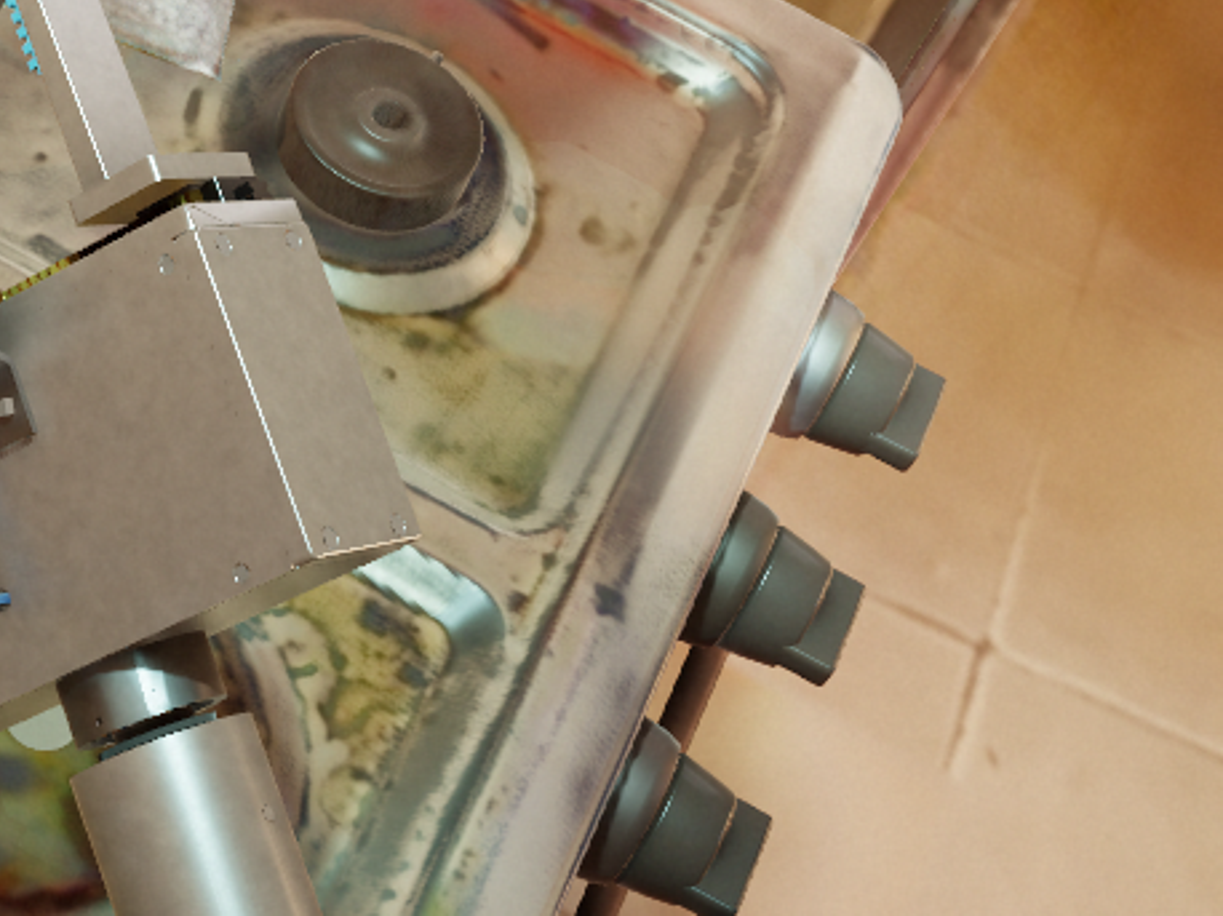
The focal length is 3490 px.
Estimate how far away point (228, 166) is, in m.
0.790
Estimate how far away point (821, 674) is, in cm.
108.8
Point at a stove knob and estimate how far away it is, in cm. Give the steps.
Pixel: (692, 837)
Opposite edges: (672, 904), (731, 788)
Span in the image = √((731 − 672)² + (904 − 788)²) = 130 px
Real span ≈ 3.8 cm
Distance = focal length × real span / span in the image = 3490 × 3.8 / 130 = 102.0 cm
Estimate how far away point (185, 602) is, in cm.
75.8
